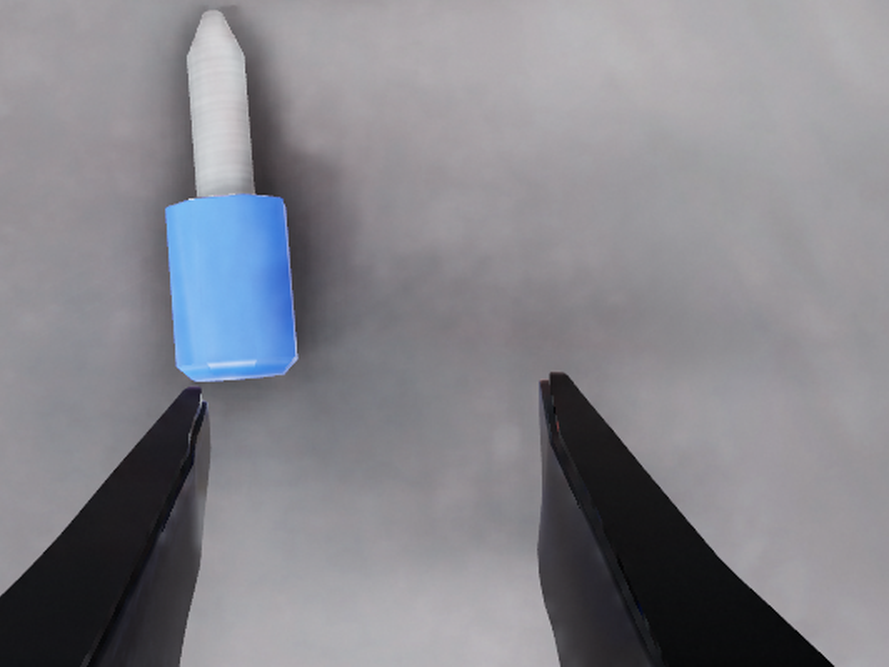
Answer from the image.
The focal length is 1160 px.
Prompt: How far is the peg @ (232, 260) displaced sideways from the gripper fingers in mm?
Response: left 18

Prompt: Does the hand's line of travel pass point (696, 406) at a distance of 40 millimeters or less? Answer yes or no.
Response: No

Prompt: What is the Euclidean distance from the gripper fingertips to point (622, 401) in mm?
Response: 50

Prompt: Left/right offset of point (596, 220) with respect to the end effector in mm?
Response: right 33

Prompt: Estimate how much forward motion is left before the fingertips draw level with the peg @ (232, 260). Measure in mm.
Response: 21

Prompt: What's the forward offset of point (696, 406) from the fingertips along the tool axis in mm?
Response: 25

